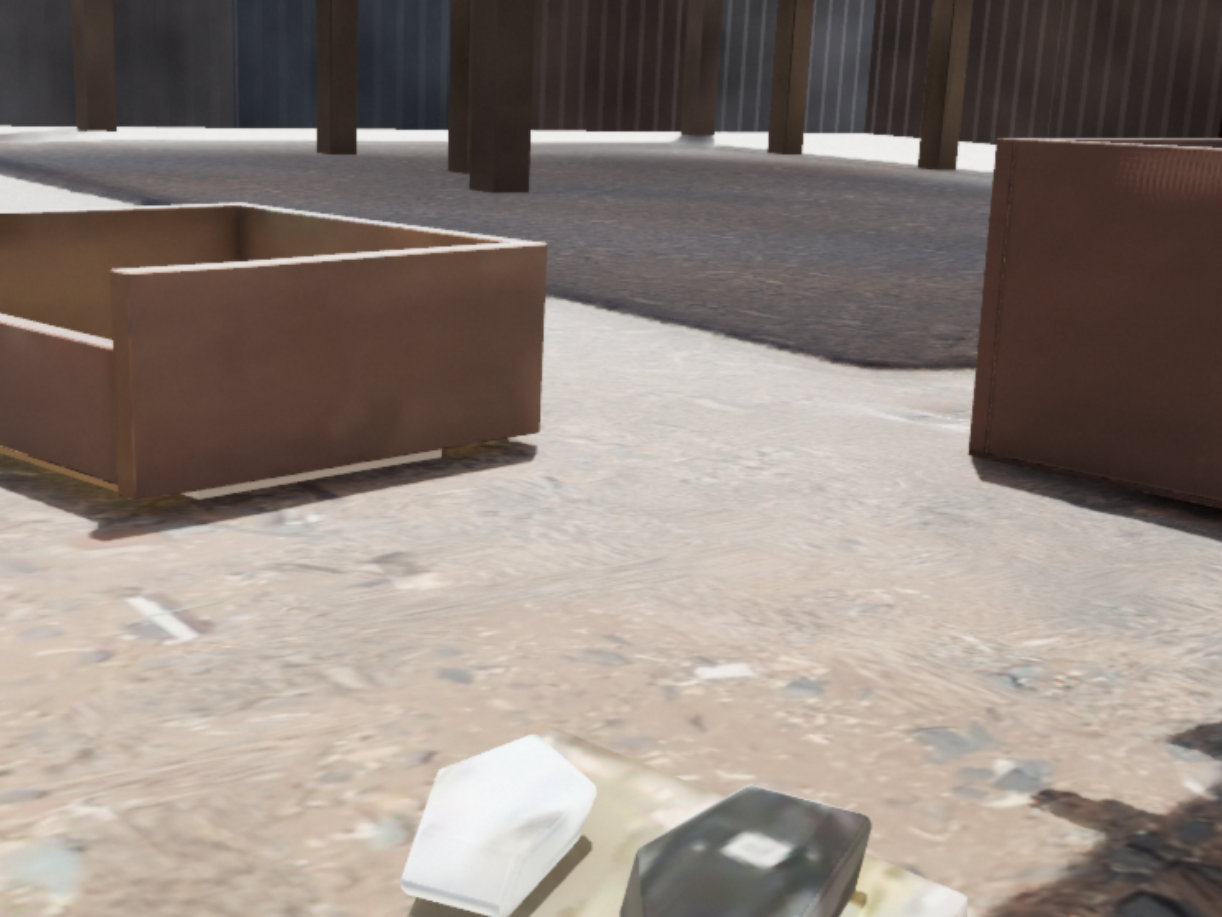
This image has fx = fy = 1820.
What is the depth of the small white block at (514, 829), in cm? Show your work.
True size ≈ 3.9 cm
Edges: (429, 799), (569, 848)
Size in pixels = √((569 − 429)² + (848 − 799)²) = 148 px
Distance from the camera = focal length × true size ÷ size in pixels = 1820 × 3.9 ÷ 148 = 48.0 cm
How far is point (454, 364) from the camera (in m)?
1.166
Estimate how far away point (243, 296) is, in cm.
103.3
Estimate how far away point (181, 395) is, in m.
1.019
